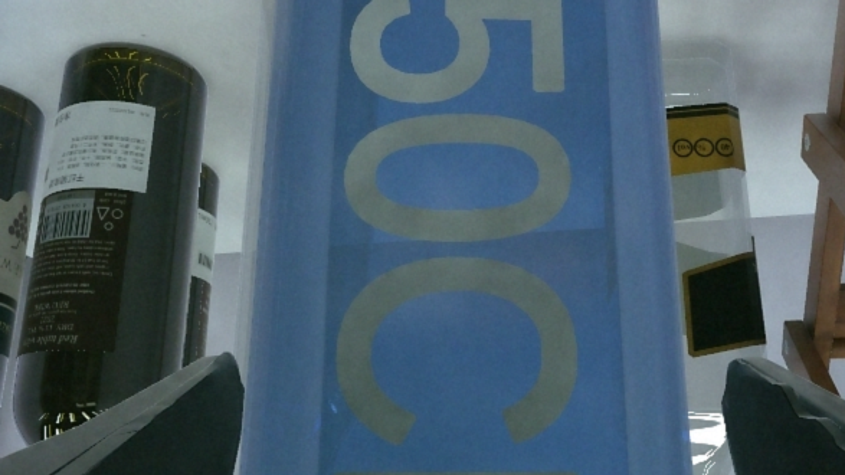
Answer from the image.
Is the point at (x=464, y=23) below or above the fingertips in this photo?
above
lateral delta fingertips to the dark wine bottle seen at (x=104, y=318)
left 6.6 inches
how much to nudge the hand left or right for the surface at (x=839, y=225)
right 6.1 inches
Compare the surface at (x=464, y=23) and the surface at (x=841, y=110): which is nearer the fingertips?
the surface at (x=464, y=23)
